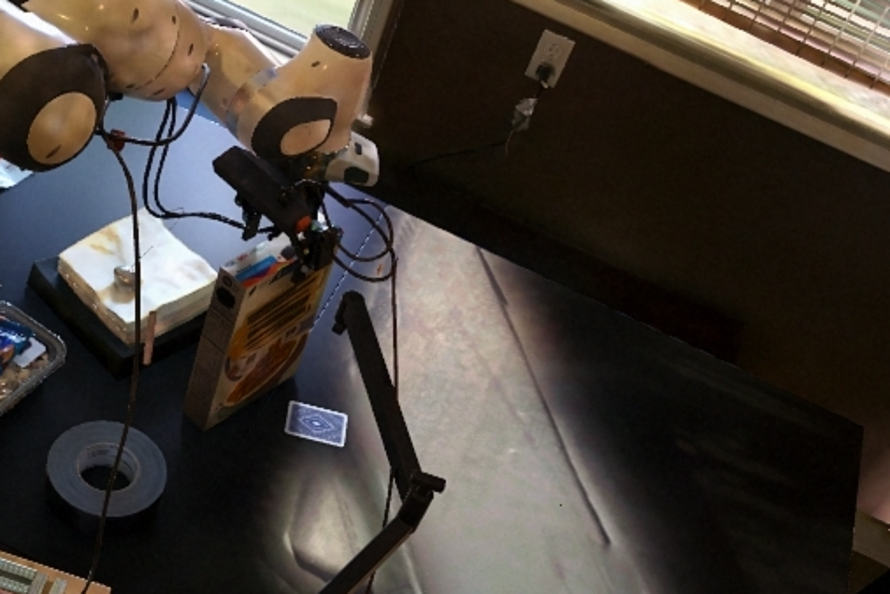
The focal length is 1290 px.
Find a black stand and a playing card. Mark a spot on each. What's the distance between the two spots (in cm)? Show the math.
Black stand: at (113, 347), depth ≈ 182.5 cm
Playing card: at (322, 420), depth ≈ 188.9 cm
Difference across the image ≈ 31.4 cm
Depth difference = 188.9 - 182.5 = 6.4 cm
Distance = √(difference across the image² + depth difference²) = √(31.4² + 6.4²) = 32.0 cm
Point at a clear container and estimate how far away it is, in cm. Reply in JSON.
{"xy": [14, 385], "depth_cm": 169.7}
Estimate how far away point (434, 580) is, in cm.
175.1
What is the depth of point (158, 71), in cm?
119.0
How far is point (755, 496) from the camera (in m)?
2.03
